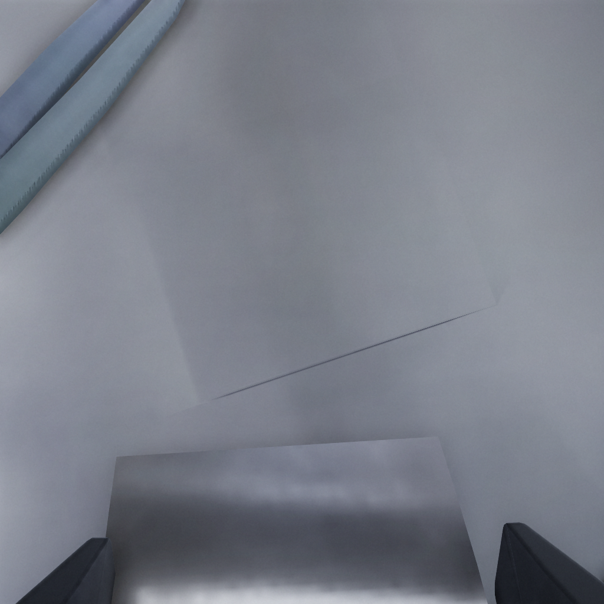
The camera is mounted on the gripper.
Comparing pixel (554, 588) and pixel (566, 378), the more distant object is pixel (566, 378).
Of pixel (451, 472) and pixel (406, 477), the camera is farther from pixel (451, 472).
Compared with pixel (256, 527), pixel (384, 113) is farther from the lens by 0.06 m.
Measured from the camera, the tweezers at (33, 143) is 0.17 m away.
